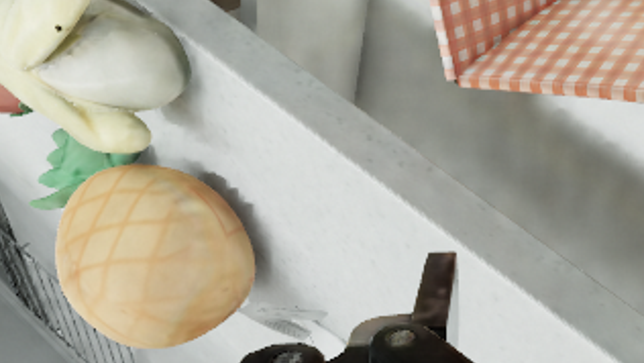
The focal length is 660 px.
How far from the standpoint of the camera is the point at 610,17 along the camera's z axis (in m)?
0.282

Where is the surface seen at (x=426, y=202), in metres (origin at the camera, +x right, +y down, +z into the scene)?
(0.044, 0.009, 0.270)

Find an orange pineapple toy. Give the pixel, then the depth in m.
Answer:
(194,264), 0.339 m

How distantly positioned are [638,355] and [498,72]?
0.134m

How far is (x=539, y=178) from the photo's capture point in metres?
0.416

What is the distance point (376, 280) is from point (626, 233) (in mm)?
178

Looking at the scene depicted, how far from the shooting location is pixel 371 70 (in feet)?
1.606

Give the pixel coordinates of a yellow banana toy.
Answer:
(100, 88)

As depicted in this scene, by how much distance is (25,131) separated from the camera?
0.564 meters

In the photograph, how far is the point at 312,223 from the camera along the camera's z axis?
32.8 cm

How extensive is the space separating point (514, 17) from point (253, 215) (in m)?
0.168

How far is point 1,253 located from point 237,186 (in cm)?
52.1

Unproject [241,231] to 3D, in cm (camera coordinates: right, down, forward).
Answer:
(-3.8, 2.7, 36.7)

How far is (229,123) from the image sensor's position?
33.9 cm

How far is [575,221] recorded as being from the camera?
1.341 ft

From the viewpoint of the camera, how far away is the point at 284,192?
0.334 metres
